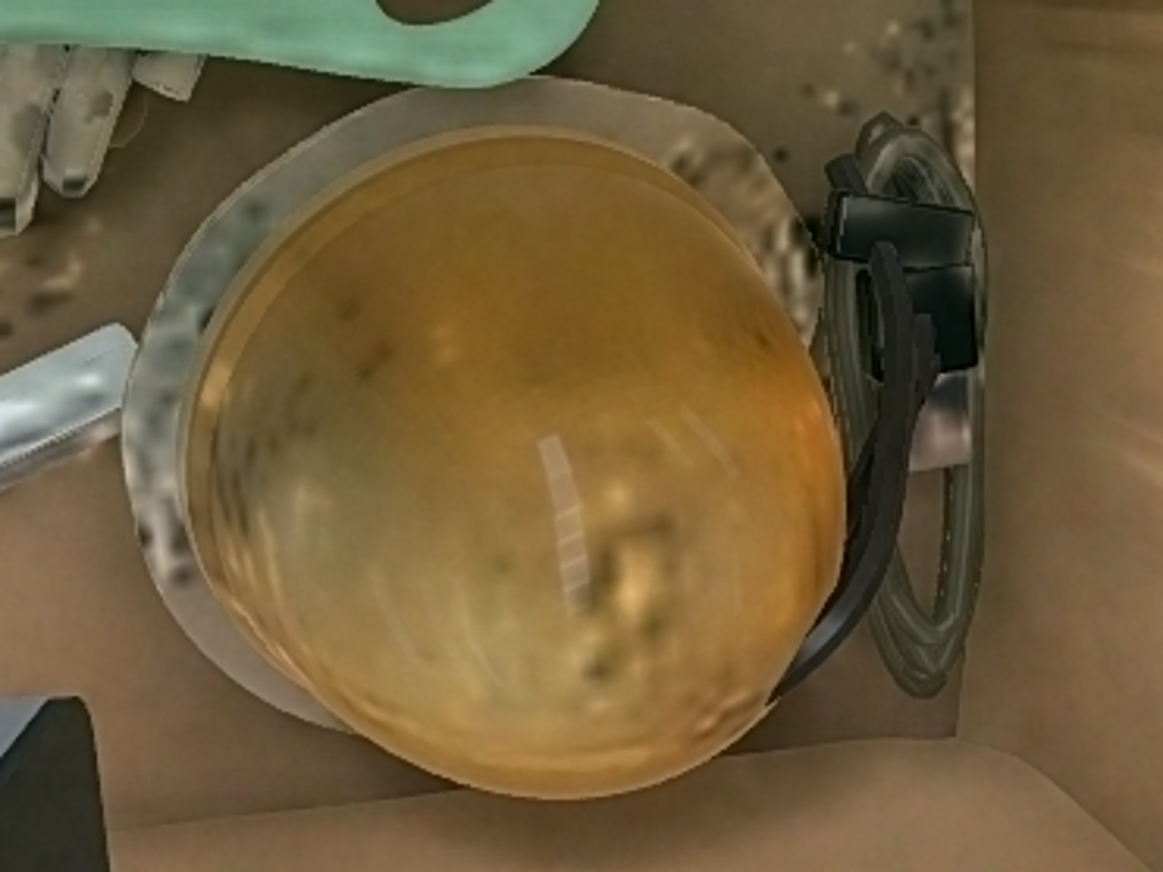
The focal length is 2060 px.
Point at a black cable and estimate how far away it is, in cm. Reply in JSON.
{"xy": [913, 192], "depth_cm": 26.1}
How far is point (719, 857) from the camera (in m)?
0.244
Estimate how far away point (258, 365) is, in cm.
21.8
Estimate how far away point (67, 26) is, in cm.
20.2
